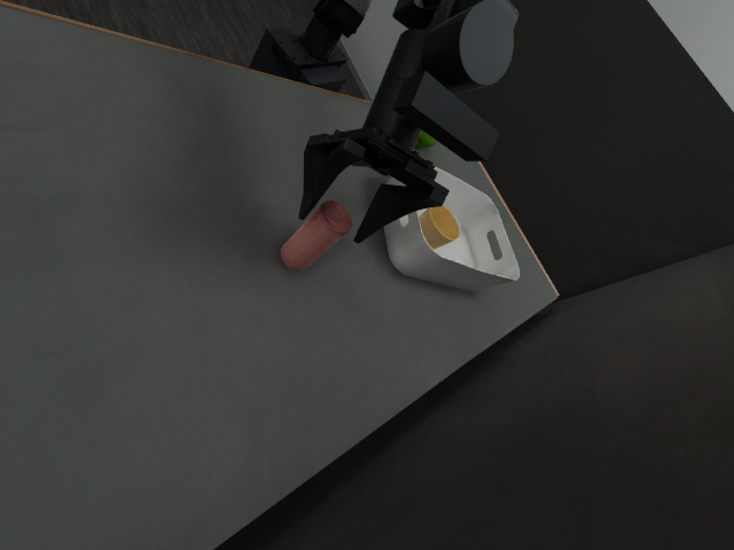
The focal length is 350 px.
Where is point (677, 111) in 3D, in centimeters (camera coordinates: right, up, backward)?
(77.7, 41.2, -91.9)

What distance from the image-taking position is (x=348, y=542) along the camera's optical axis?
0.951 feet

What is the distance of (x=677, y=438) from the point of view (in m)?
0.251

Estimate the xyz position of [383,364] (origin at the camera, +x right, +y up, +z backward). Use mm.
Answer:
(21, -127, -489)

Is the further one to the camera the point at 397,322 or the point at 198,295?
the point at 397,322

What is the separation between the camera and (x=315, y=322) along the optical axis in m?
0.447

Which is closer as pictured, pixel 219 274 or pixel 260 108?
pixel 219 274

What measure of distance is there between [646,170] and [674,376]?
34.44 inches

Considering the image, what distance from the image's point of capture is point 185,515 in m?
0.281

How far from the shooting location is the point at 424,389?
1.708 feet

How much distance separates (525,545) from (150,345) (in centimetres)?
33.0

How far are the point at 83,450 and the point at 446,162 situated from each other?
908mm

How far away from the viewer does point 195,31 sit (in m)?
1.695

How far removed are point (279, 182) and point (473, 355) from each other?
0.445m

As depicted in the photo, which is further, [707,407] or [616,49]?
[616,49]

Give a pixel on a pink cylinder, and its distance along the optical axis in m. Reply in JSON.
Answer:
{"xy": [325, 233], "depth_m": 0.395}

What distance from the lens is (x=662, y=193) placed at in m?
0.969

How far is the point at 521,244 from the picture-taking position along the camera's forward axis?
1003mm
